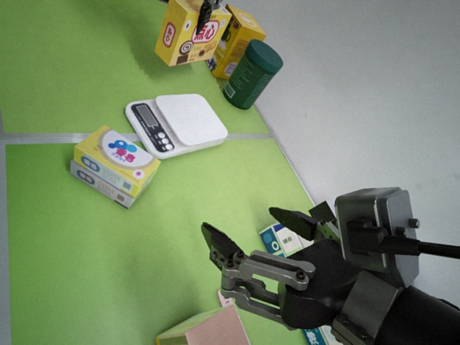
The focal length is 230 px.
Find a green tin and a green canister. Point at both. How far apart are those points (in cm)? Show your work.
Green tin: at (252, 76), depth ≈ 60.2 cm
Green canister: at (266, 62), depth ≈ 56.9 cm
Difference across the image ≈ 3.7 cm
Depth difference = 60.2 − 56.9 = 3.3 cm
Distance = √(difference across the image² + depth difference²) = √(3.7² + 3.3²) = 5.0 cm
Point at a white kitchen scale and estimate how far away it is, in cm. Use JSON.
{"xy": [185, 112], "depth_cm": 50.5}
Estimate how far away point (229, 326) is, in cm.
24.3
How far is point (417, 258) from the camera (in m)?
0.136
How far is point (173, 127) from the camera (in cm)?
46.3
